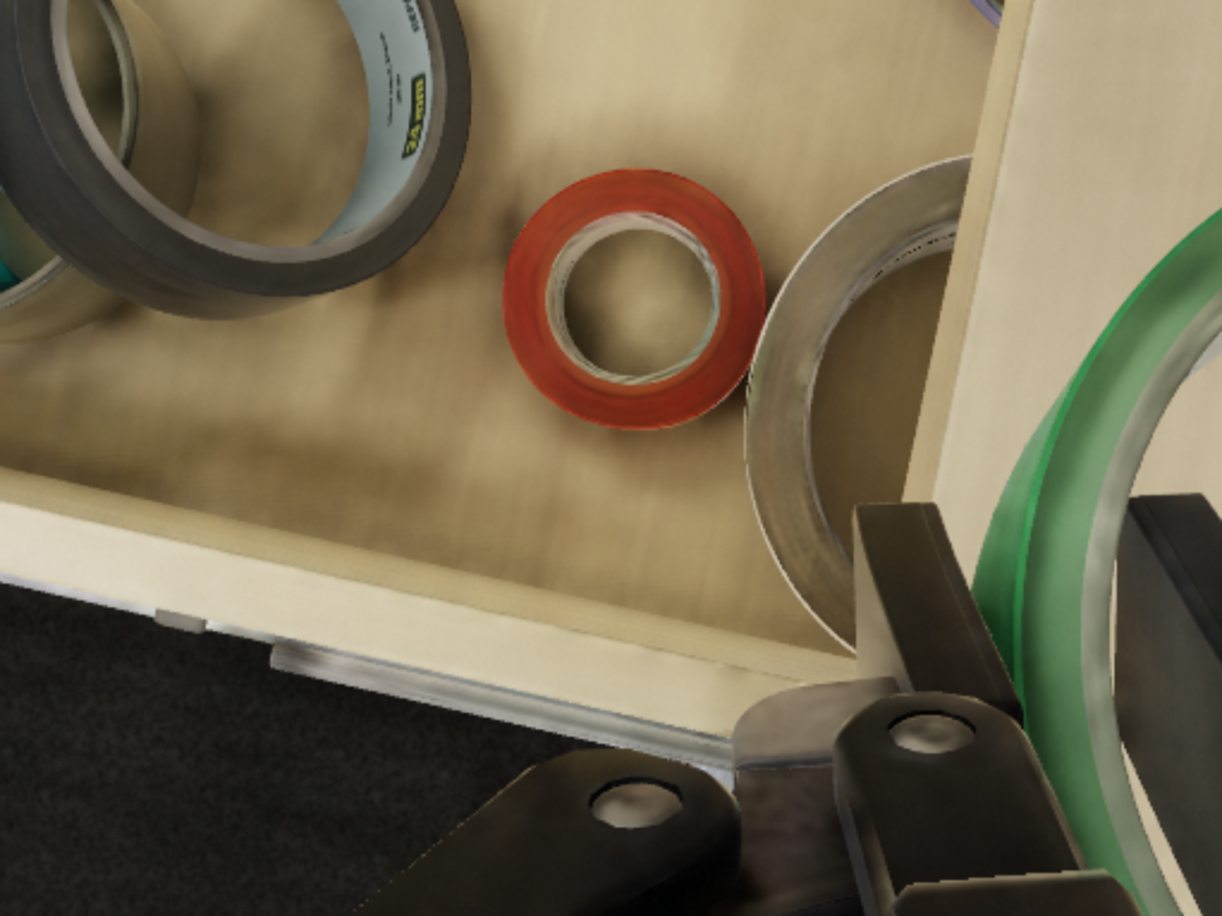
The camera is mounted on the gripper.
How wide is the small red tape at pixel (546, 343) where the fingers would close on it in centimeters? That'd be about 5.3 centimetres.
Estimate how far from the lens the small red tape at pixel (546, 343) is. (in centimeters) About 41.0 centimetres from the camera.
